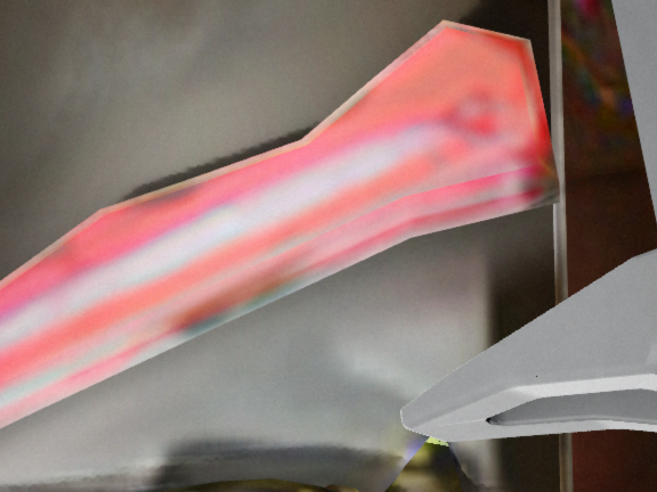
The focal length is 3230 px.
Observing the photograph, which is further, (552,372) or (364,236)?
(364,236)

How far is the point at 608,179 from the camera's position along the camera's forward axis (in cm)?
117.8

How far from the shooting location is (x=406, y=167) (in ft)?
2.453

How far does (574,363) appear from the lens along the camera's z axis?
53.5 cm

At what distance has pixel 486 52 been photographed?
75.8 cm

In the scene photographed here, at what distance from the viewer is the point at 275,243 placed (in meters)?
0.744

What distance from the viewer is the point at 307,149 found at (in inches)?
29.66

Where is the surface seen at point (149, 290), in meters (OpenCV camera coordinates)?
(-0.041, 0.010, 0.743)

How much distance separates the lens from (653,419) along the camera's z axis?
1.866ft

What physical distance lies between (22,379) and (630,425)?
0.677 ft

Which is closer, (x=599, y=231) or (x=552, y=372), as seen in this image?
(x=552, y=372)

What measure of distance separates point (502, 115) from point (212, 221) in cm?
7.2

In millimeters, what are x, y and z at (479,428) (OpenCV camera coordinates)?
(27, 33, 579)

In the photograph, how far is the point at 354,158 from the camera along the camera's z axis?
0.751 m

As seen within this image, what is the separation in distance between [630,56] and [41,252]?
253 millimetres

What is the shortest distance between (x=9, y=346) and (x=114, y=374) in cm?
2.6

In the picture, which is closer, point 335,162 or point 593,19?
point 335,162
